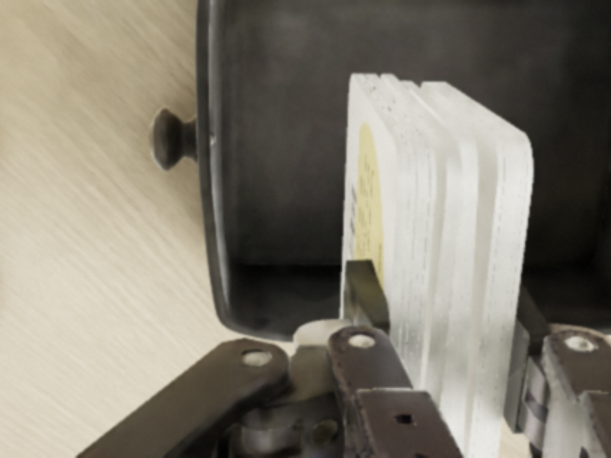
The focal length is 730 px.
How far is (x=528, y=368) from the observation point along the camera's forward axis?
5.32 inches

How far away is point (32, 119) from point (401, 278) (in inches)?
8.64

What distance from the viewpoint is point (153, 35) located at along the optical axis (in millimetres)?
293

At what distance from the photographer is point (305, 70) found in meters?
0.29

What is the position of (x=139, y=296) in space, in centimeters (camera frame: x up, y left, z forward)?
(-3.1, 7.7, 33.5)

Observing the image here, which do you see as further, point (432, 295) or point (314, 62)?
point (314, 62)

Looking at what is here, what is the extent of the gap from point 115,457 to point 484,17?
0.807ft

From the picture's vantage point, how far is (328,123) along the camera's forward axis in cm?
29.9

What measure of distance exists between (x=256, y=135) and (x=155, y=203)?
0.06 m

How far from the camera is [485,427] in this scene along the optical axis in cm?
14.8

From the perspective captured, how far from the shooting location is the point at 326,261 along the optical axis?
31.6 centimetres

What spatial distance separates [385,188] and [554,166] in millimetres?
184

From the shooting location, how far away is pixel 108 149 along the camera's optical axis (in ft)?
1.01

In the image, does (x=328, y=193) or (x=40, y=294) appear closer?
(x=328, y=193)

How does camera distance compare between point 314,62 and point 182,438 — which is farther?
point 314,62

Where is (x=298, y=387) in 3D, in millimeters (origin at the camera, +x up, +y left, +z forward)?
(-27, 1, 122)

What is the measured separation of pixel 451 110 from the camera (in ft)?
0.57
